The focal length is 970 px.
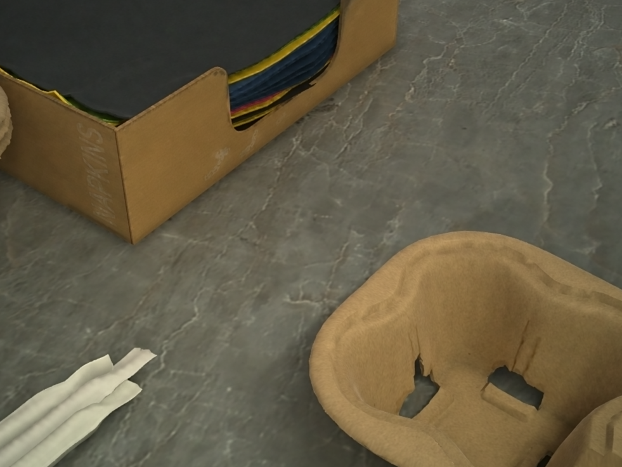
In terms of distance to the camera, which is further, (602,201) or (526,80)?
(526,80)

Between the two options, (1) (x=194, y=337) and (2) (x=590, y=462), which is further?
(1) (x=194, y=337)

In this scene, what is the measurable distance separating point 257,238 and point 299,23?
0.11 metres

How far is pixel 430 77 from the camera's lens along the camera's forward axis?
1.666ft

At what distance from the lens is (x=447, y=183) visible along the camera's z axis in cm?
44.2

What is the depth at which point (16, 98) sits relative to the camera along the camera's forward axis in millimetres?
401

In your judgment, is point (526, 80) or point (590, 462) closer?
point (590, 462)

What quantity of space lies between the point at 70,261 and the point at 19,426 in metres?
0.09

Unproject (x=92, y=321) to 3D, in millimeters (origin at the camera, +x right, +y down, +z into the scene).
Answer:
(-85, 34, 377)

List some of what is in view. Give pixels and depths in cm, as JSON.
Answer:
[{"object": "brown cardboard cup carrier", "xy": [531, 325], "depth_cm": 33.3}, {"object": "brown cardboard box", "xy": [177, 157], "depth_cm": 40.7}]

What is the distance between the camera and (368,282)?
32.8cm

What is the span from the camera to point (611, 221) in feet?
1.39

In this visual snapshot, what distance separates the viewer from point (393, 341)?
32.3 centimetres

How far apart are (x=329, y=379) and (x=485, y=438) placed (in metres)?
0.07

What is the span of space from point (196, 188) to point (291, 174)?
0.05 meters

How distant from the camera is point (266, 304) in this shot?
384 millimetres

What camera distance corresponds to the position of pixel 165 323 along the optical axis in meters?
0.38

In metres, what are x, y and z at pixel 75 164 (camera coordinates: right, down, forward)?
(-0.098, -0.029, 0.401)
